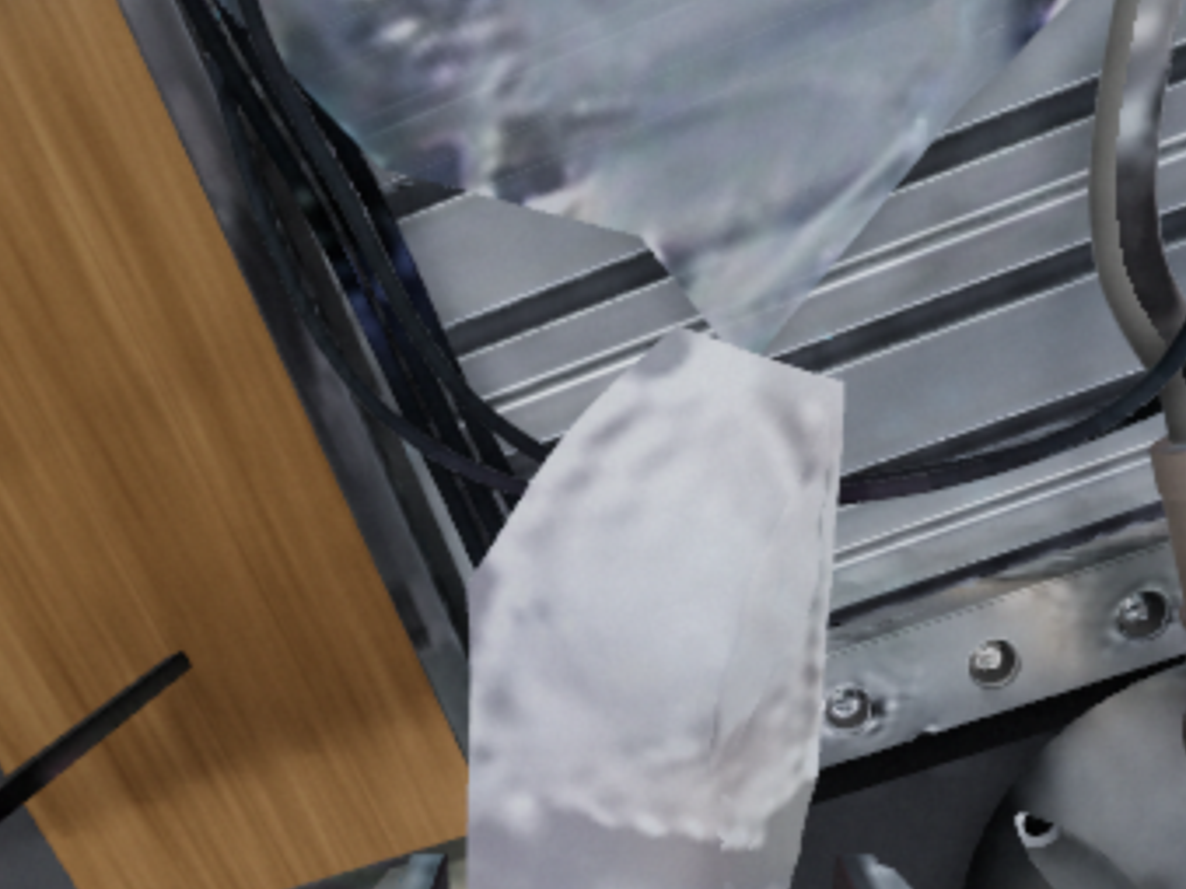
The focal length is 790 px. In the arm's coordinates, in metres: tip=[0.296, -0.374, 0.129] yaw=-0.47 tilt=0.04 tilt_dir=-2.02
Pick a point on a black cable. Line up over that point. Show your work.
Black cable: pixel (855, 491)
Going straight down, the gripper lands at: (630, 627)
Offset right in the image ≈ 0.050 m
Offset up in the image ≈ 0.057 m
Image right, in the arm's axes = (cos(yaw), sin(yaw)) = (cos(-0.47), sin(-0.47)) = (0.892, -0.453)
Image up, in the arm's axes = (-sin(yaw), cos(yaw)) = (0.453, 0.892)
Move = offset right · image right + offset up · image up = 0.050 · (0.892, -0.453) + 0.057 · (0.453, 0.892) = (0.070, 0.028) m
Target = tip + move = (0.296, -0.374) + (0.070, 0.028) = (0.366, -0.346) m
Length of the move = √(0.070² + 0.028²) = 0.075 m
Lined up already (within 0.02 m)? 0.075 ≥ 0.02, so no
